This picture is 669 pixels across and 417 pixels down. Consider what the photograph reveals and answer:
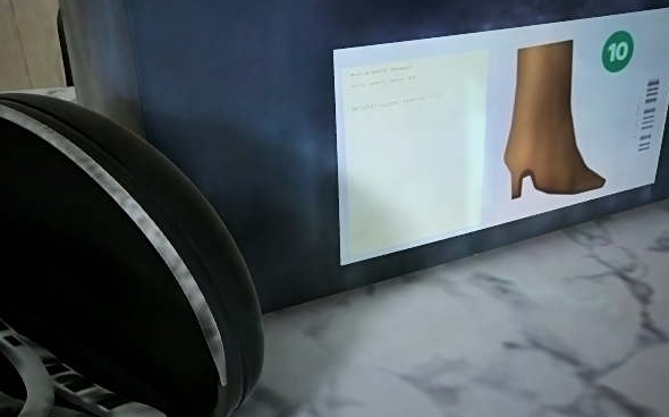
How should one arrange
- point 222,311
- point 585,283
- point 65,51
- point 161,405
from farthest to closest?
point 65,51
point 585,283
point 161,405
point 222,311

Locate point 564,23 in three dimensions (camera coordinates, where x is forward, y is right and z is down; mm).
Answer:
(235, 83, -67)

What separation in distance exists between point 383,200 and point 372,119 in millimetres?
30

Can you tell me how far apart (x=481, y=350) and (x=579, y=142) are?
0.104 m

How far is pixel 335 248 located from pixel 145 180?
98mm

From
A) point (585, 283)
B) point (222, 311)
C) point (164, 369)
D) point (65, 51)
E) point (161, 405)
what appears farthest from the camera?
point (65, 51)

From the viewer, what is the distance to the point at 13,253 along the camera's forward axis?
0.240 m

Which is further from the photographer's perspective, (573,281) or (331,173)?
(573,281)

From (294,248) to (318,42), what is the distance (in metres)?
0.069

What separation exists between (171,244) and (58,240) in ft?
0.380

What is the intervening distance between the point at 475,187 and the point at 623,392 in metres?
0.090

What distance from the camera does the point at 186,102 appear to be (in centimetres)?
18.9

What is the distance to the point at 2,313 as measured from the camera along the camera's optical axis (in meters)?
0.210

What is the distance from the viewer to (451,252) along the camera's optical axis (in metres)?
0.252

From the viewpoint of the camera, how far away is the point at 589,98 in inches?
9.95

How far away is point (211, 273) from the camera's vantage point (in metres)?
0.136

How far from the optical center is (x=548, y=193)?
0.262 metres

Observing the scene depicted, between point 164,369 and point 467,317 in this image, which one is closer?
point 164,369

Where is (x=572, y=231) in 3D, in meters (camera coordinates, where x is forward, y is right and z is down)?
(0.274, 0.100, 0.010)

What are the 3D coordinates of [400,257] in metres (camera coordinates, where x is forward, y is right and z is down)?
(0.242, 0.025, 0.018)

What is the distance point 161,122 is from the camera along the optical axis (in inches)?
7.41

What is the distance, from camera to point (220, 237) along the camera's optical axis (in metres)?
0.142

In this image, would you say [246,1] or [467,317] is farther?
[467,317]
